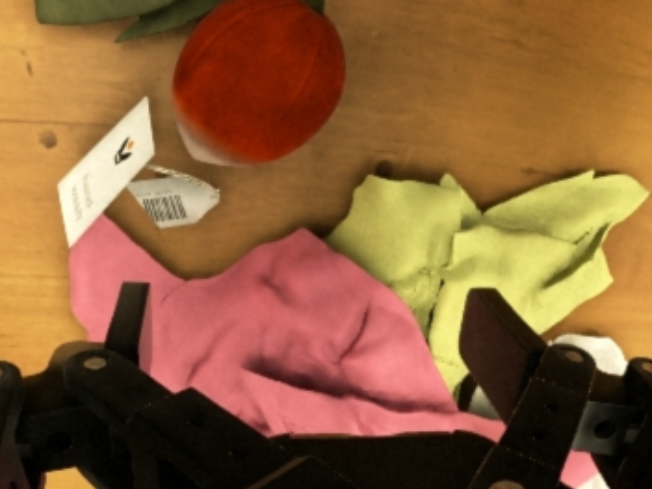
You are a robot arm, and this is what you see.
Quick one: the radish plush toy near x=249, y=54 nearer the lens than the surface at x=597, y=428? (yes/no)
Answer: no
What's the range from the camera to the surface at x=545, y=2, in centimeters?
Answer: 28cm
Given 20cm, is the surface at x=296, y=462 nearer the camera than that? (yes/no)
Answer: yes
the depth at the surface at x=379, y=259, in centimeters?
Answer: 28cm
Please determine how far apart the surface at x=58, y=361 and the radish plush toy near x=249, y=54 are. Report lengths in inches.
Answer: 5in
